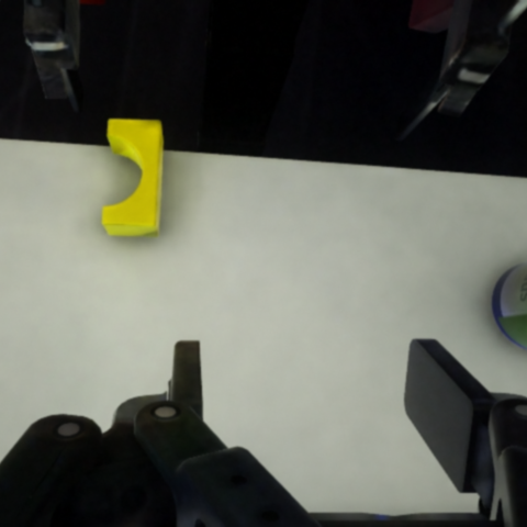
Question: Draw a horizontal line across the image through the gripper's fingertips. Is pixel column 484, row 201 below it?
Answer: No

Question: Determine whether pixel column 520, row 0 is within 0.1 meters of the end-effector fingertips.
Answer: No

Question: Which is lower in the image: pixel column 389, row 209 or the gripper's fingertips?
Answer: The gripper's fingertips

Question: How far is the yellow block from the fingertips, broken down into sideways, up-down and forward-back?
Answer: 0.069 meters left, then 0.006 meters up, then 0.169 meters forward

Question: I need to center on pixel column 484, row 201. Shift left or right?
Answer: Right

